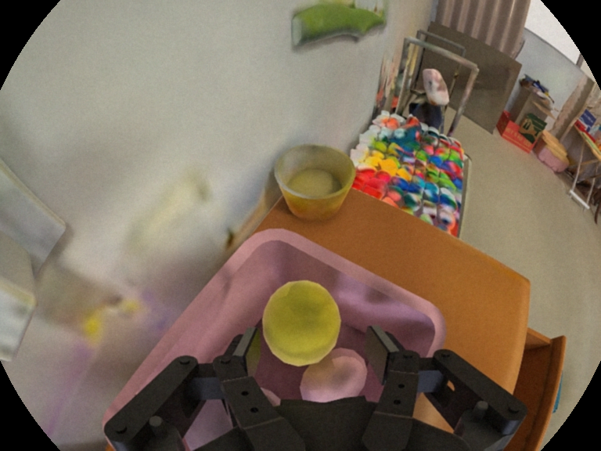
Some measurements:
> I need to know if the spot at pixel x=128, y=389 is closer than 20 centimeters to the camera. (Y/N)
Y
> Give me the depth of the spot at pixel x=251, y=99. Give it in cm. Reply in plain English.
The spot at pixel x=251, y=99 is at a depth of 18.1 centimeters.
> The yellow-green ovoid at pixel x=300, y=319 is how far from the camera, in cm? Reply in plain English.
The estimated depth of the yellow-green ovoid at pixel x=300, y=319 from the camera is 10.1 centimeters.
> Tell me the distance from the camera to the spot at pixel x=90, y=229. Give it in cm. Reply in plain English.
The spot at pixel x=90, y=229 sits 9.9 centimeters from the camera.
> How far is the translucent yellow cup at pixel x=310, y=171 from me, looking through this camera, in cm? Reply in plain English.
Along the camera's viewing axis, the translucent yellow cup at pixel x=310, y=171 is 29.9 centimeters out.
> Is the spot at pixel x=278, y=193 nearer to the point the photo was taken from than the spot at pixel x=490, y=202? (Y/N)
Y
